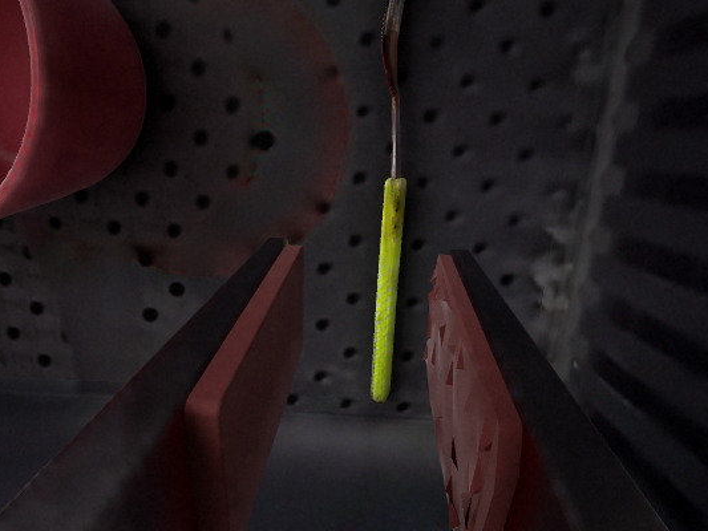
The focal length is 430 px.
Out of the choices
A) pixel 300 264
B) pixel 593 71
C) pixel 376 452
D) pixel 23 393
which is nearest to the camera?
pixel 300 264

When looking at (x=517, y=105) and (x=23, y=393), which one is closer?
(x=517, y=105)

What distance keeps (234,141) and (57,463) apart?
0.534 ft

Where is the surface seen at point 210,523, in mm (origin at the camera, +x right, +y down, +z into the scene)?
(-14, 25, 42)

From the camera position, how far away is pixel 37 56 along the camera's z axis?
0.10 meters

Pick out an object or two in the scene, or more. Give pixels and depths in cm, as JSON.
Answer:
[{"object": "green handled fork", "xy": [381, 386], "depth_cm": 18.6}]

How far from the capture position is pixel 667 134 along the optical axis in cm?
13.5

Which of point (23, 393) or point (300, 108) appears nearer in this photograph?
point (300, 108)

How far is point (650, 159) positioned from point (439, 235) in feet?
0.25

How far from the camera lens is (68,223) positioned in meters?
0.19

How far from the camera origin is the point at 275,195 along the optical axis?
181mm

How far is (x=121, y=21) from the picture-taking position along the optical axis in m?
0.15

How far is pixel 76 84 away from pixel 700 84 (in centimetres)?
17.6

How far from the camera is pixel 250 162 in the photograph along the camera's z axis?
7.02 inches

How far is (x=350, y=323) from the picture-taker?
195 millimetres

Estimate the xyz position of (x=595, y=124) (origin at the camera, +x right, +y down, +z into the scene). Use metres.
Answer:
(0.094, -0.055, 0.168)

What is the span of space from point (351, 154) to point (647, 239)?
110 millimetres

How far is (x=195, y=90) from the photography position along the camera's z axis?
0.564ft
